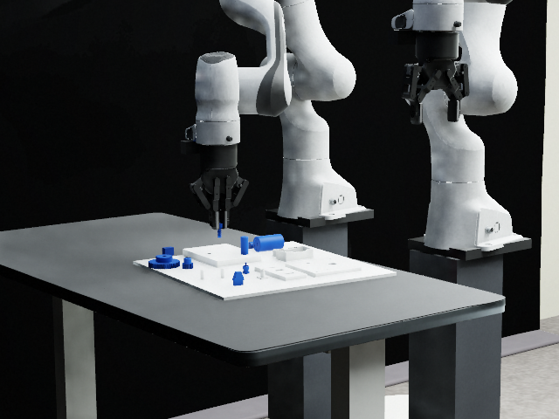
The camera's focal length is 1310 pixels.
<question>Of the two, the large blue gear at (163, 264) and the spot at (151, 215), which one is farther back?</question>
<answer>spot at (151, 215)</answer>
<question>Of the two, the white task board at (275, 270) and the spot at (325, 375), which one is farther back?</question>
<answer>spot at (325, 375)</answer>
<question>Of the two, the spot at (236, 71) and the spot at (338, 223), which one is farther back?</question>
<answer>spot at (338, 223)</answer>
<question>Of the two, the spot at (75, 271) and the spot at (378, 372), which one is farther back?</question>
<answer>spot at (75, 271)</answer>
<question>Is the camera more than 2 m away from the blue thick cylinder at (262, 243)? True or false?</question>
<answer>True.</answer>
